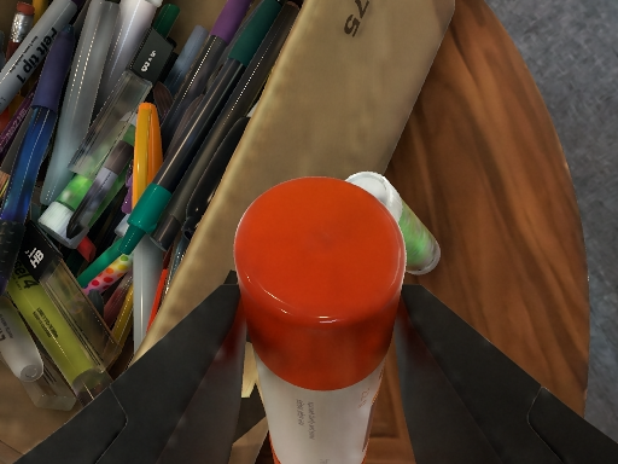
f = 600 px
A string stretched from the spot at pixel (385, 33) to the lead case seen at (88, 326) would measure 160 millimeters.
A string stretched from the green tube seen at (419, 260) to the blue pen seen at (35, 137) would measure 178 millimeters.
A string stretched from the spot at pixel (193, 151) to the spot at pixel (418, 377) would measure 170 millimeters.
A string stretched from the spot at pixel (24, 407) to the spot at pixel (9, 299) would measure 65 millimeters.
A string stretched from the spot at pixel (42, 19) to the spot at pixel (156, 168) would measure 119 millimeters.
